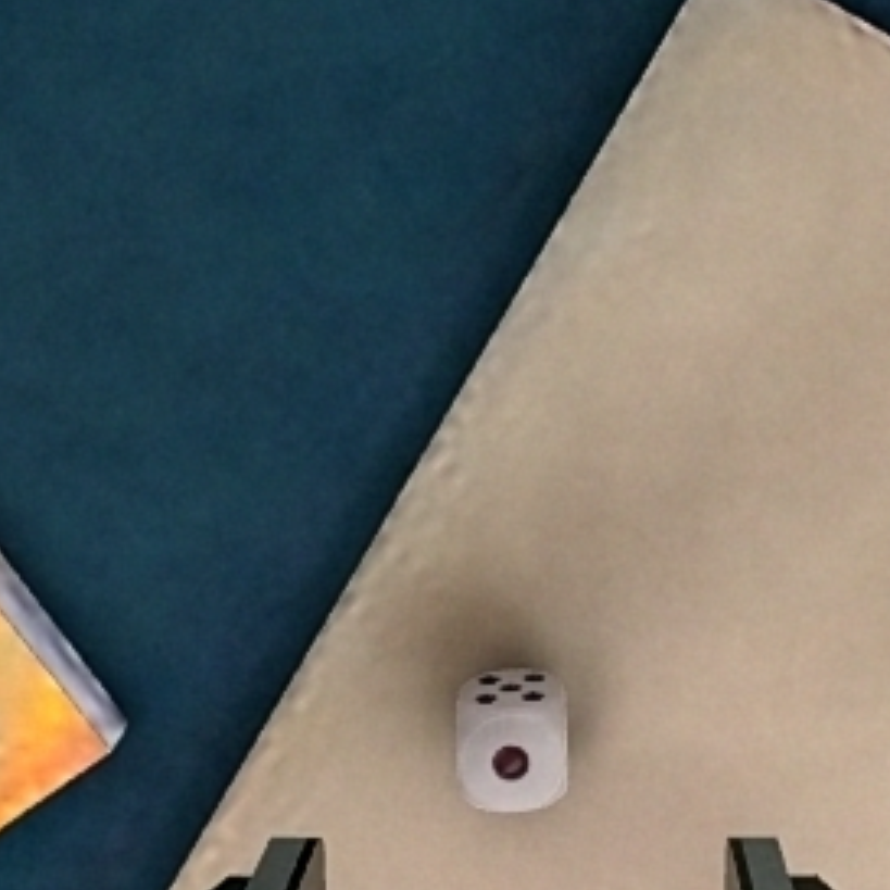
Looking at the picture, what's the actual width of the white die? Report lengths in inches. 0.7 in
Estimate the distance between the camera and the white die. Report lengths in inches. 9.0 in
